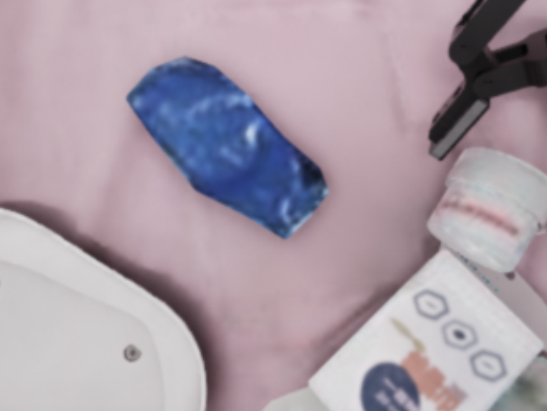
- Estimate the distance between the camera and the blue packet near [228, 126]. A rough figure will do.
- Approximately 10 inches.
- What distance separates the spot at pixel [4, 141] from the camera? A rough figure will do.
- Approximately 10 inches.
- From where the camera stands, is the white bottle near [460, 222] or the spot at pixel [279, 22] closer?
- The white bottle near [460, 222].
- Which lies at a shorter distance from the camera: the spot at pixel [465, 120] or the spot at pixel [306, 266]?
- The spot at pixel [465, 120].
